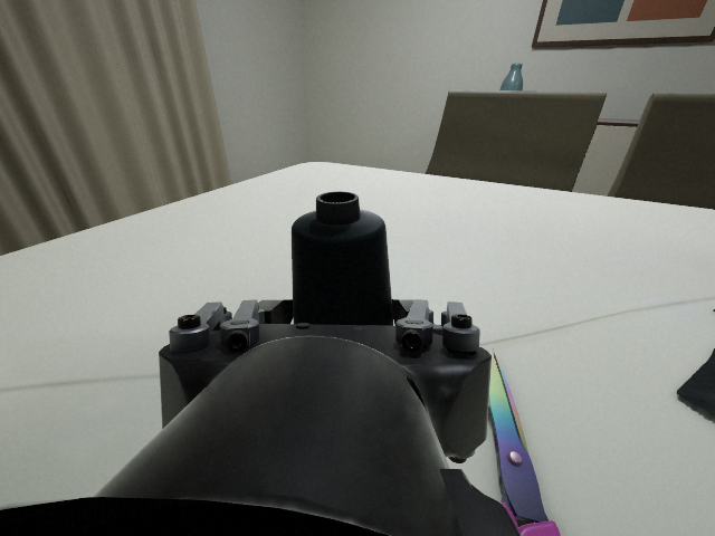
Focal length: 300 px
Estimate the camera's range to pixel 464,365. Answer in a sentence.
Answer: I'd estimate 76 mm.
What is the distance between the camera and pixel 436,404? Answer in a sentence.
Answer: The depth is 67 mm.
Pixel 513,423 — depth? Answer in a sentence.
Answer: The camera is 208 mm from pixel 513,423.
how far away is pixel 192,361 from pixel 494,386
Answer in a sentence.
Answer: It's about 227 mm.
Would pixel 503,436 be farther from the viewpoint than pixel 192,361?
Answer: Yes.
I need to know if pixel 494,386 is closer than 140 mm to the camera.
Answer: No.
